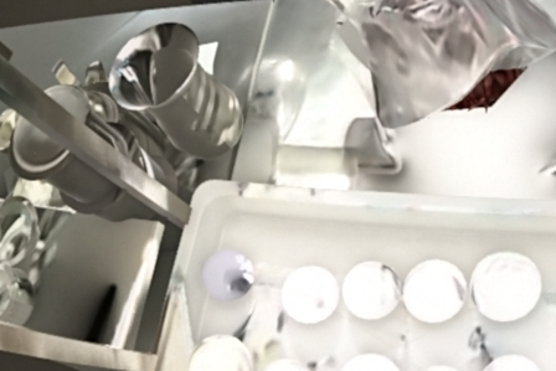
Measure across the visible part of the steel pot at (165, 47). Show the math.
Real size ≈ 21.7 cm
Opposite edges: (129, 41), (234, 145)
Size in the image = √((234 - 129)² + (145 - 41)²) = 148 px
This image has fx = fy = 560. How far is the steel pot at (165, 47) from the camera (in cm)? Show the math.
Distance from the camera = focal length × real size / size in the image = 560 × 21.7 / 148 = 82.1 cm
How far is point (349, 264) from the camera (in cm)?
69.8
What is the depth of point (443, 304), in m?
0.59
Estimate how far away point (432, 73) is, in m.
0.68
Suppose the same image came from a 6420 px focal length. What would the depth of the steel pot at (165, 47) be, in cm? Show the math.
Distance from the camera = focal length × real size / size in the image = 6420 × 21.7 / 148 = 941.3 cm
